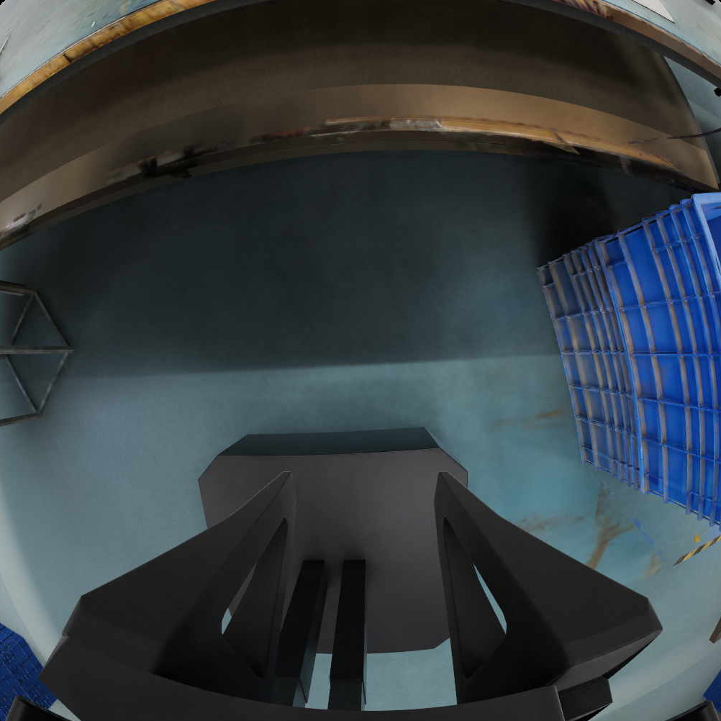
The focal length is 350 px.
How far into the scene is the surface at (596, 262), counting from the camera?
Approximately 65.9 centimeters.

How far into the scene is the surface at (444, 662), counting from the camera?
Approximately 97.0 centimeters.

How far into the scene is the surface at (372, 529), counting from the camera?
Approximately 70.8 centimeters.

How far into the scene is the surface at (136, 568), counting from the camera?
Approximately 4.5 centimeters.

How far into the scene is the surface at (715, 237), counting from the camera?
Approximately 54.9 centimeters.

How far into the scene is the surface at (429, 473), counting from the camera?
Approximately 70.2 centimeters.

